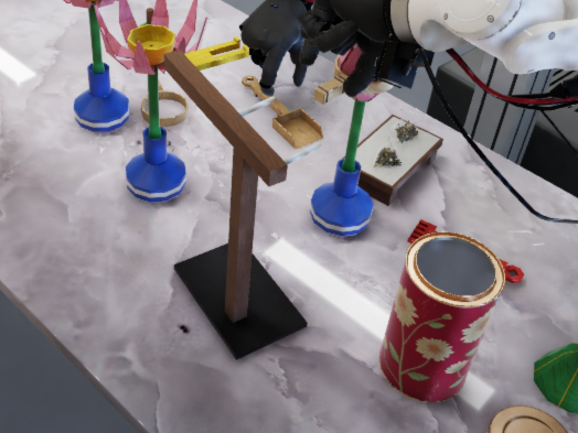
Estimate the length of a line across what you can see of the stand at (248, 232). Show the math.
Physical span ≈ 36.7 cm
Opposite edges: (239, 38), (255, 351)
Apparent span = √((255 - 239)² + (351 - 38)²) = 313 px
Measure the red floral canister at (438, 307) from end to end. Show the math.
Physical span ≈ 19.8 cm
Opposite edges: (403, 394), (468, 236)
Apparent span = √((468 - 403)² + (394 - 236)²) = 171 px
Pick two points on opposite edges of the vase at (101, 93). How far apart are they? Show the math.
Physical span ≈ 9.4 cm
Opposite edges: (101, 72), (101, 131)
Apparent span = 131 - 72 = 59 px
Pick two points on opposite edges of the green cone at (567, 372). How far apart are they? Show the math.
Physical span ≈ 7.4 cm
Opposite edges: (564, 346), (574, 412)
Apparent span = √((574 - 564)² + (412 - 346)²) = 67 px
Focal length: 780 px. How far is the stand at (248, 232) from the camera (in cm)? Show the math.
Depth = focal length · physical span / apparent span = 780 · 36.7 / 313 = 91.5 cm
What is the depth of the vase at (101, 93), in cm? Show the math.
Depth = focal length · physical span / apparent span = 780 · 9.4 / 59 = 124.3 cm
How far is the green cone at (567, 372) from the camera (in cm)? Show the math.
Depth = focal length · physical span / apparent span = 780 · 7.4 / 67 = 86.1 cm
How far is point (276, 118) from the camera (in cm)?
123.8
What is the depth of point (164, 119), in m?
1.22
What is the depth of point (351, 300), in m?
0.99
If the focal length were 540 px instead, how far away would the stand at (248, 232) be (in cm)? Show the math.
Depth = focal length · physical span / apparent span = 540 · 36.7 / 313 = 63.3 cm
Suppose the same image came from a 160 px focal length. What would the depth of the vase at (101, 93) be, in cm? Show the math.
Depth = focal length · physical span / apparent span = 160 · 9.4 / 59 = 25.5 cm
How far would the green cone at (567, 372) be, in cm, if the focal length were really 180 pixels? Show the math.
Depth = focal length · physical span / apparent span = 180 · 7.4 / 67 = 19.9 cm
